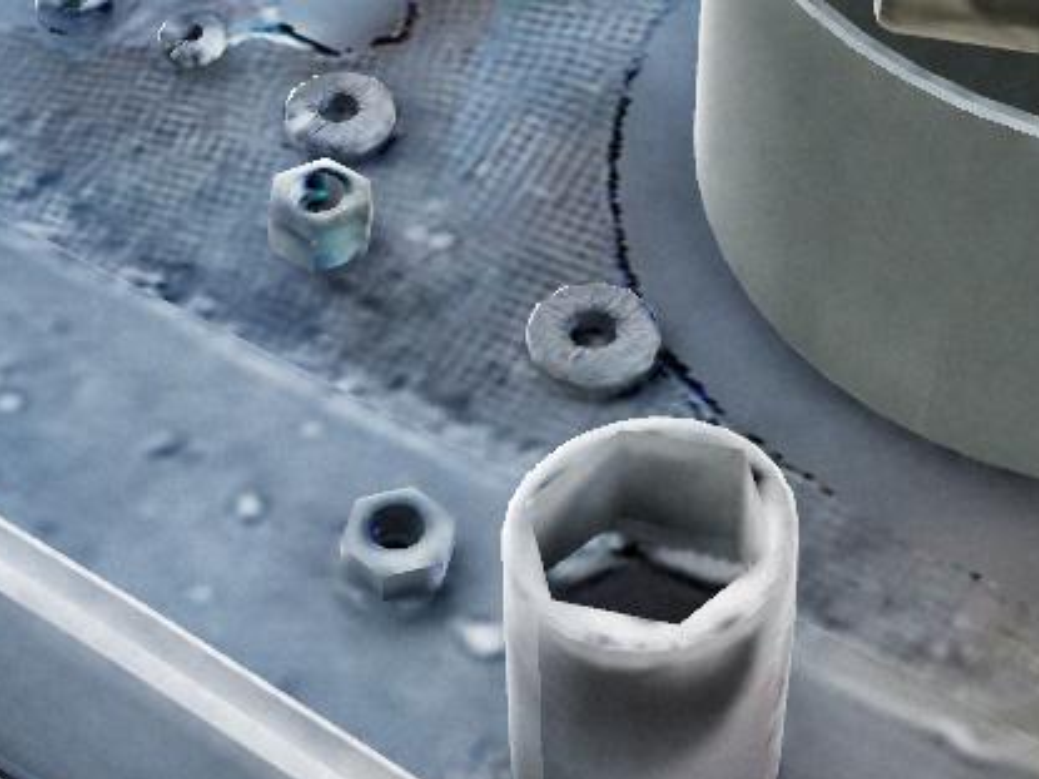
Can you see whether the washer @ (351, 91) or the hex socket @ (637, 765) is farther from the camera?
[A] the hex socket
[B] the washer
[B]
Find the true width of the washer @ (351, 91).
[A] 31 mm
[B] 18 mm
[B]
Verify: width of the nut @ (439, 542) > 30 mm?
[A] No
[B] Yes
[A]
